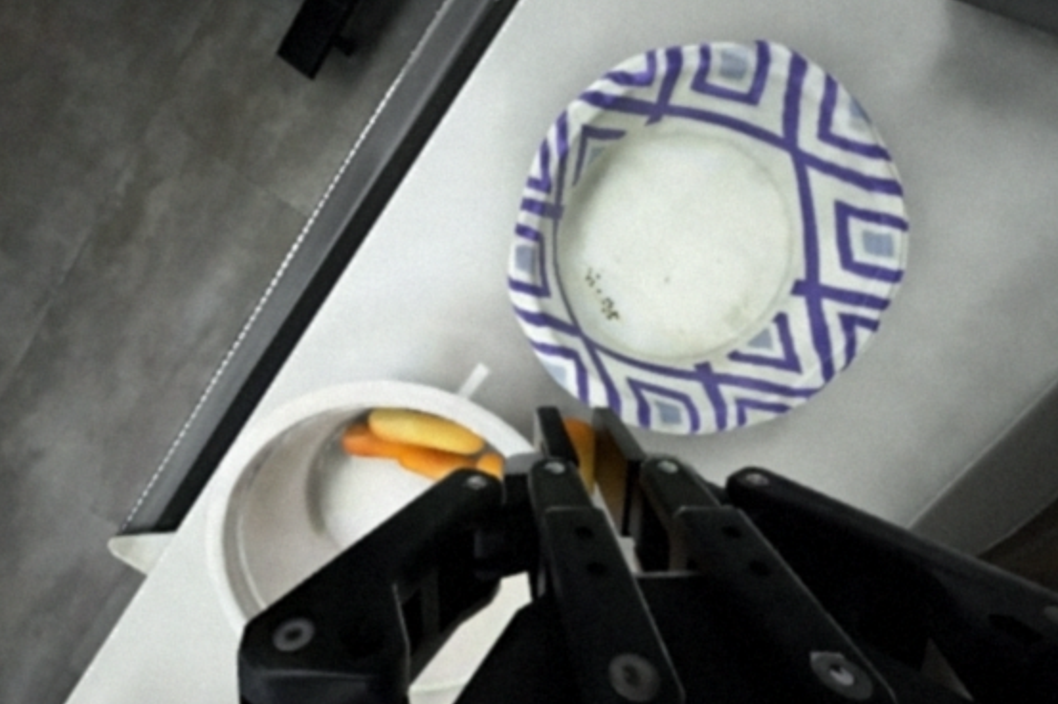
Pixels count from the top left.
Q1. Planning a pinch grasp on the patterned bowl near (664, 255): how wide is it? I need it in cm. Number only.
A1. 15

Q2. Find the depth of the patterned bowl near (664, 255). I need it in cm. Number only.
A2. 23

